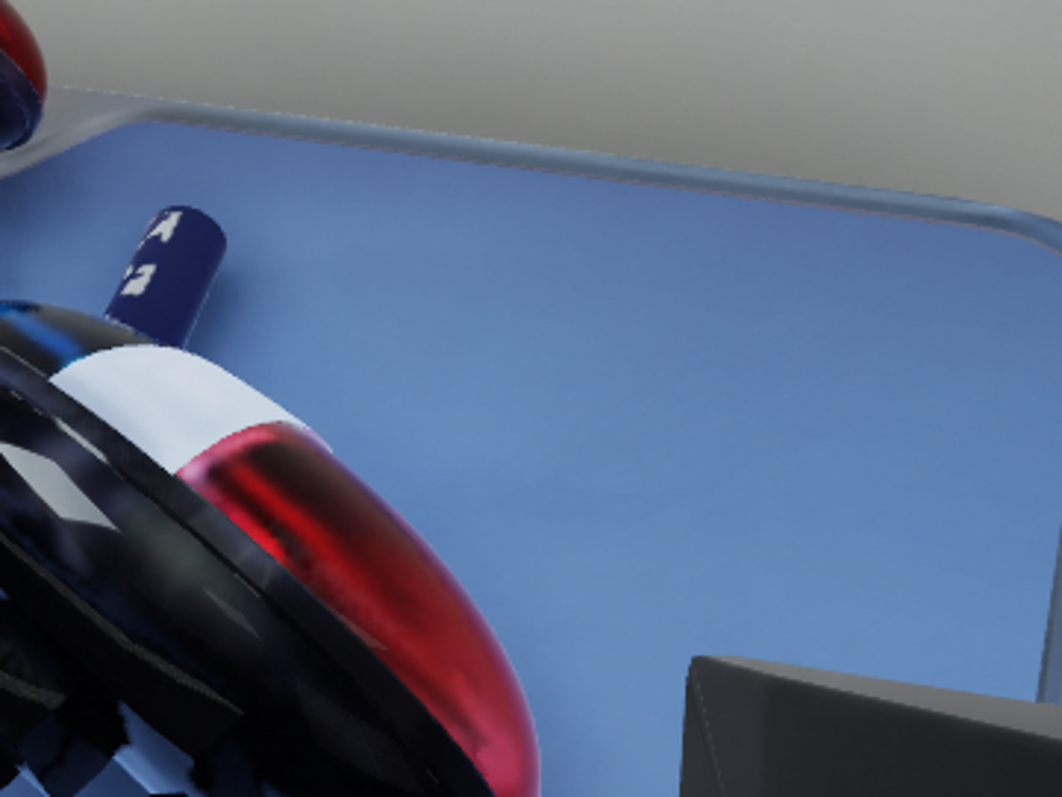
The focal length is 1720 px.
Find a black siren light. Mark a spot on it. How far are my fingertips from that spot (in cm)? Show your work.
Where the fingertips would meet: pixel (214, 779), depth ≈ 10.6 cm
Black siren light: pixel (186, 539), depth ≈ 18.0 cm
Forward = object depth - fingertip depth = 18.0 - 10.6 = 7.4 cm
Right of the fingertips ≈ -0.6 cm
Down from the fingertips ≈ -0.5 cm
Total distance = √(forward² + right² + down²) = √(7.4² + (-0.6)² + (-0.5)²) = 7.4 cm
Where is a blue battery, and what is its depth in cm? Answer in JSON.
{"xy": [192, 254], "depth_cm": 28.2}
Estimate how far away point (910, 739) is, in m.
0.070
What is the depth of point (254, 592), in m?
0.175
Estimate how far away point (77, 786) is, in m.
0.199
